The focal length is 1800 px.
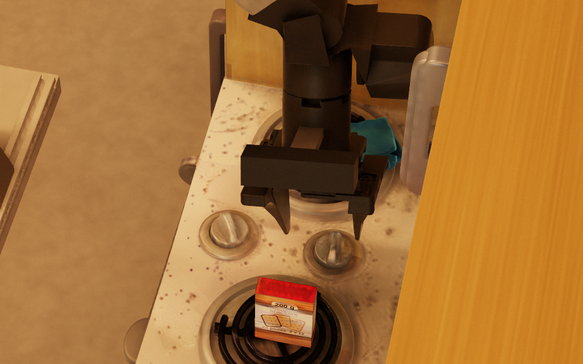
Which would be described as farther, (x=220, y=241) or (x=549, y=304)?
(x=220, y=241)

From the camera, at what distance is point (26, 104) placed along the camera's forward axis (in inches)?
64.43

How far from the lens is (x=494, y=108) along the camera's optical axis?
1137 millimetres

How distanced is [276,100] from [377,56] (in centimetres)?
29.5

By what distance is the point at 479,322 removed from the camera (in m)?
1.042

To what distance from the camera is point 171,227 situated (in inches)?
93.12

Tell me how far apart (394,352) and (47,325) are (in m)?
1.298

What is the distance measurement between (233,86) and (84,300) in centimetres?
65.2

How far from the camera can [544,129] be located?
112.8 centimetres

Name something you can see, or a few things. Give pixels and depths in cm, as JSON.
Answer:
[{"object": "stove knob", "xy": [341, 251], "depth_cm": 160.1}]

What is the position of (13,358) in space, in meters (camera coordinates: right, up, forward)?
(-0.345, -0.219, 2.242)

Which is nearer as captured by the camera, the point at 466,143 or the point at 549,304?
the point at 549,304

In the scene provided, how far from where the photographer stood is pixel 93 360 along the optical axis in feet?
7.357

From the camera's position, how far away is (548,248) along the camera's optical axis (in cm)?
107.4

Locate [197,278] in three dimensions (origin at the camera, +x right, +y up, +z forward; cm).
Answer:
(-8.3, -8.5, 159.5)

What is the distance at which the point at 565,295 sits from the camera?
105.4 cm

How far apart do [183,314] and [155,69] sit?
3.272ft

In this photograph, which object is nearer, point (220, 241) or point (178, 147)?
point (220, 241)
